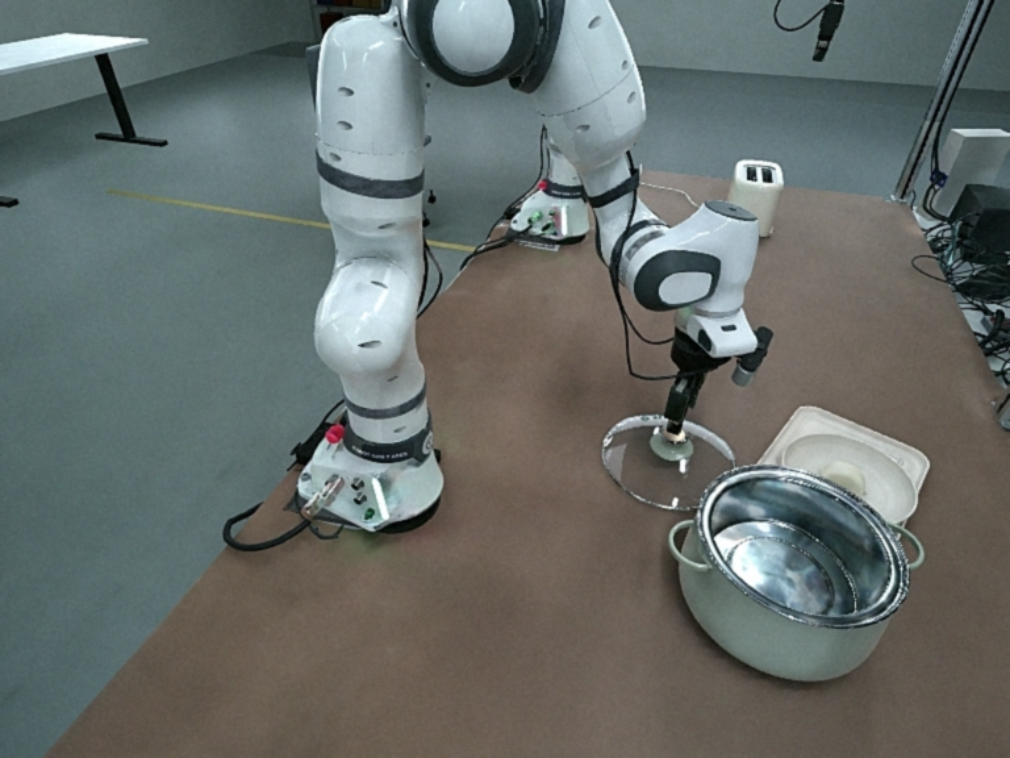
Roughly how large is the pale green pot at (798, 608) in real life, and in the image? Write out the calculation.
Physical span ≈ 27.1 cm
Edges: (730, 653), (841, 485)
Span in the image = √((841 − 730)² + (653 − 485)²) = 201 px
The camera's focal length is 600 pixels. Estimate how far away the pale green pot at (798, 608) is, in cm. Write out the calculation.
Distance from the camera = focal length × physical span ÷ span in the image = 600 × 27.1 ÷ 201 = 80.9 cm
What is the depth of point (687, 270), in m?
0.745
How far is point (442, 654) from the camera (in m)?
0.761
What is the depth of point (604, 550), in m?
0.887
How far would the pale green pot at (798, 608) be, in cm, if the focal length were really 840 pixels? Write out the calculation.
Distance from the camera = focal length × physical span ÷ span in the image = 840 × 27.1 ÷ 201 = 113.3 cm
